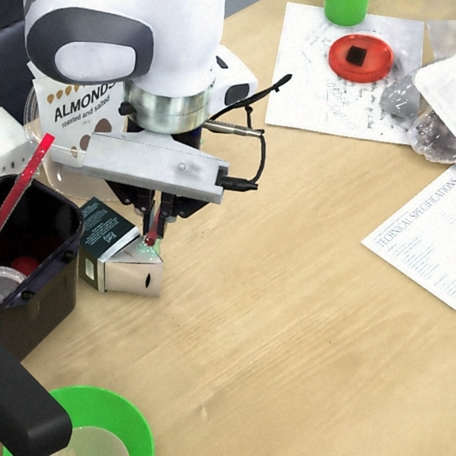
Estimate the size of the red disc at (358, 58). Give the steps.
Real size ≈ 9.6 cm
Edges: (328, 58), (393, 58)
Size in the image = 393 - 328 = 65 px
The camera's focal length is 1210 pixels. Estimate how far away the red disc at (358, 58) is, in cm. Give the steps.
Distance = focal length × real size / size in the image = 1210 × 9.6 / 65 = 178.7 cm
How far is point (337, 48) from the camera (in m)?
1.791
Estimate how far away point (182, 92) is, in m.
1.100
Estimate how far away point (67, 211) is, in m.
1.368
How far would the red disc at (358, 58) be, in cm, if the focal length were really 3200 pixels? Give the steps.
Distance = focal length × real size / size in the image = 3200 × 9.6 / 65 = 472.6 cm
